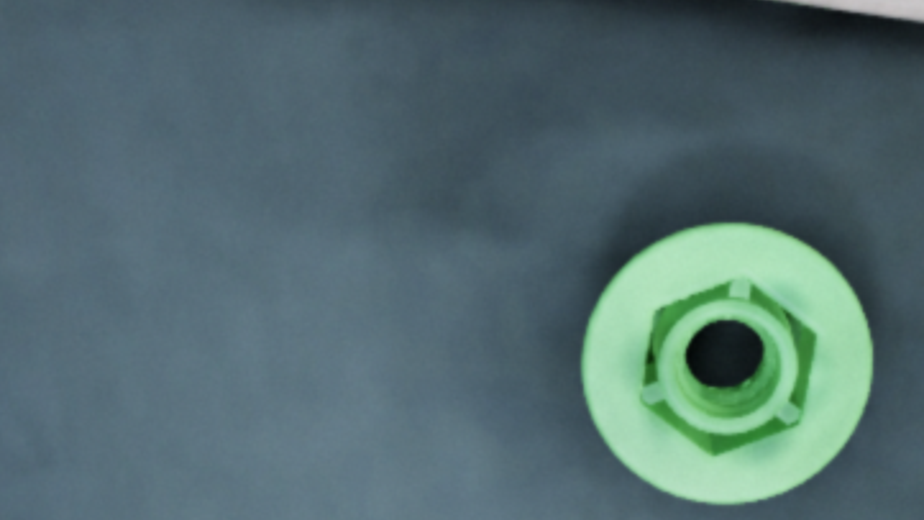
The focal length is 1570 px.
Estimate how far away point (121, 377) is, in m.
0.20
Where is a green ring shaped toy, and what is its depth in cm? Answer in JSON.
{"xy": [636, 413], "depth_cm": 18.5}
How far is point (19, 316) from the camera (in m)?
0.20
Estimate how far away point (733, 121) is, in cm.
19.1
